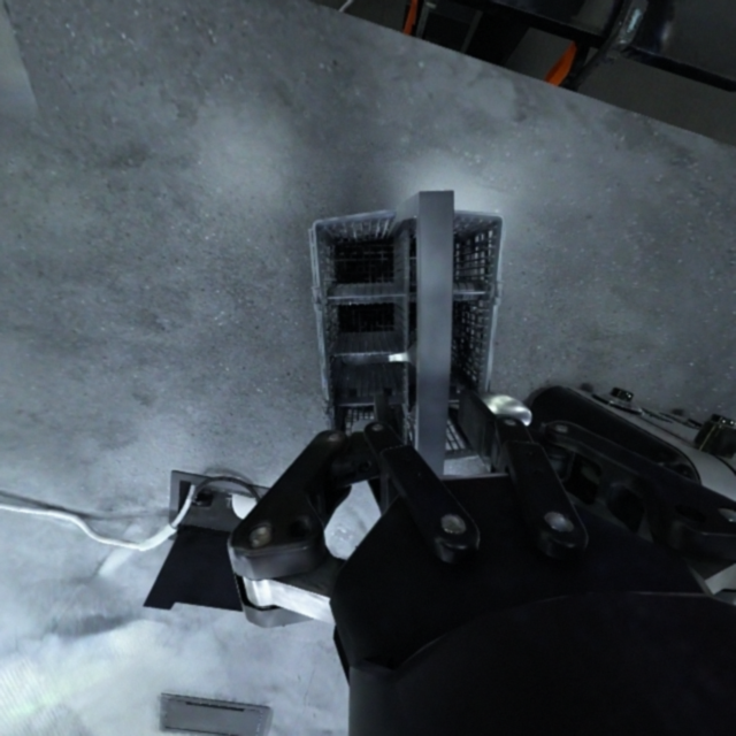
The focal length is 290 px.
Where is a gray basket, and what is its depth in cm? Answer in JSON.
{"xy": [443, 243], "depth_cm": 13.7}
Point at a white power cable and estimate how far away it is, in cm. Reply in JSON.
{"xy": [143, 545], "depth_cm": 42.2}
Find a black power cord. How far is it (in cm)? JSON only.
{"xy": [200, 497], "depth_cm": 45.2}
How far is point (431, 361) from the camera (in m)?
0.15
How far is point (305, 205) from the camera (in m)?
0.32
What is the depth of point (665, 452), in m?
0.24
